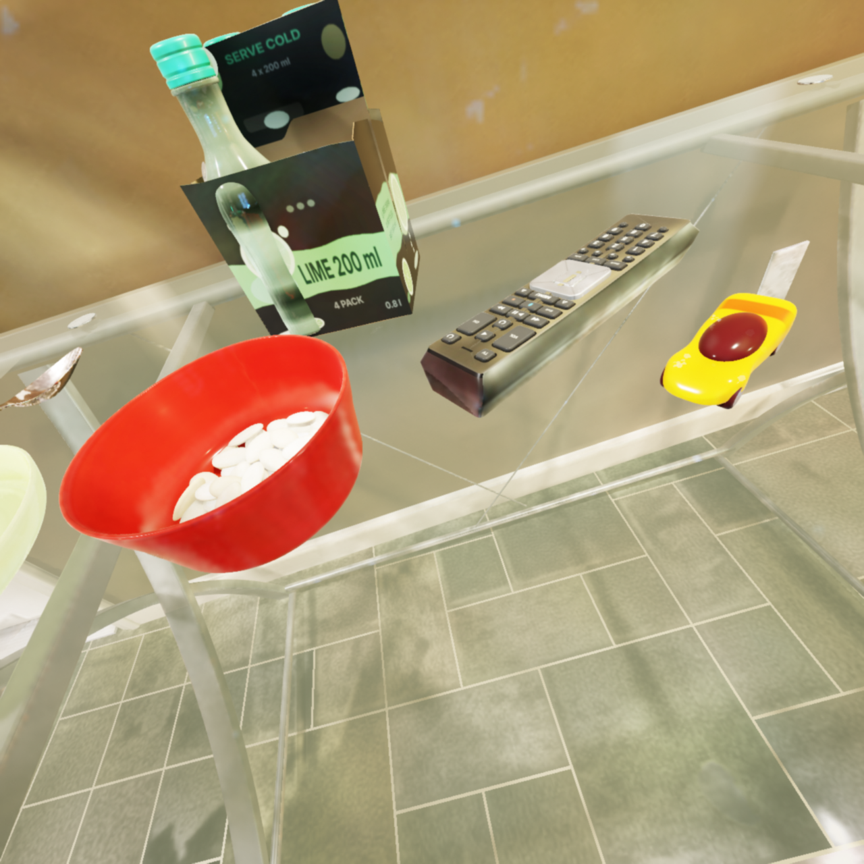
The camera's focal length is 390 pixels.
Judging by the image, how wide do you think the remote control is? 1.8 in
What width must the gripper clear to close on the small toy? 1.2 in
How far is it from the remote control seen at (514, 349) over to the spoon seen at (55, 377)? 15.9 in
What is the depth value of the spoon? 13.7 in
